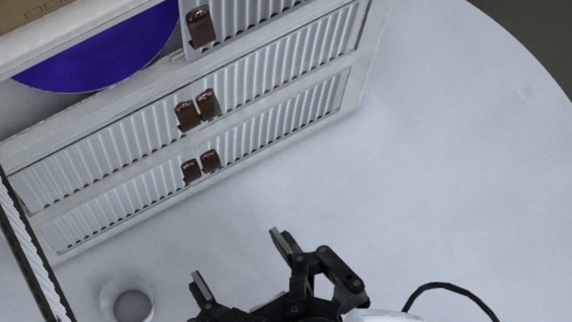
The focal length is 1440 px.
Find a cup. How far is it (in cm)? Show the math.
Location: (128, 304)
Edge pixels: (99, 301), (155, 301)
Size in pixels = 155 - 99 = 56 px
Real size ~ 7.0 cm
Distance = focal length * real size / size in pixels = 1440 * 7.0 / 56 = 180.0 cm
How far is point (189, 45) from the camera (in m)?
1.20
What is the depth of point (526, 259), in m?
1.83
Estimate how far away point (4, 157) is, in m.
1.24
